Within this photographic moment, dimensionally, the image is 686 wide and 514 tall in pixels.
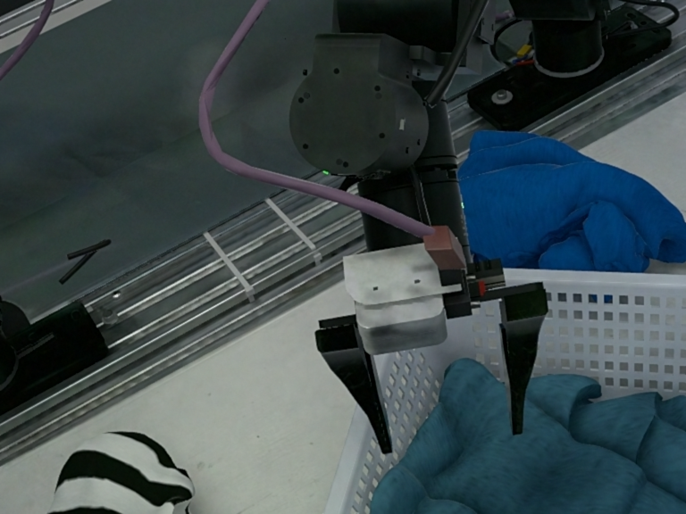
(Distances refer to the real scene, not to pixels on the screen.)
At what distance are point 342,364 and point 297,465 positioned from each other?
0.858 ft

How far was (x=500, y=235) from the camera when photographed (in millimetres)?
934

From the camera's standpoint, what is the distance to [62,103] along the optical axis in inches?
51.72

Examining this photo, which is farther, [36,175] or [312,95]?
[36,175]

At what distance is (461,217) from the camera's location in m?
0.691

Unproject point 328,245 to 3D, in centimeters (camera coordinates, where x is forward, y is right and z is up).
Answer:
(109.1, -1.3, 1.0)

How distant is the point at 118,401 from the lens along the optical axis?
1.027 metres

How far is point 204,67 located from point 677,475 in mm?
705

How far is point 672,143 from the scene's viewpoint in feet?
3.575

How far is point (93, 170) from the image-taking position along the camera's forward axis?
1.220m

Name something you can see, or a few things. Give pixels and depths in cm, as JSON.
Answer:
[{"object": "white plastic basket", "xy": [635, 282], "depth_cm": 84.3}]

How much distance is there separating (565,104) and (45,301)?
20.07 inches

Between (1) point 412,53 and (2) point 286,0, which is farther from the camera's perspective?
(2) point 286,0

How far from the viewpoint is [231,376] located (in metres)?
1.000

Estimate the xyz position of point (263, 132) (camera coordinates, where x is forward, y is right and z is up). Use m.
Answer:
(1.210, -0.078, 0.122)

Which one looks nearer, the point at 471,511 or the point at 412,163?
the point at 412,163

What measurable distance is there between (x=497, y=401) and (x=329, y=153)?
32.0 cm

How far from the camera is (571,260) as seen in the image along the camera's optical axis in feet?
3.020
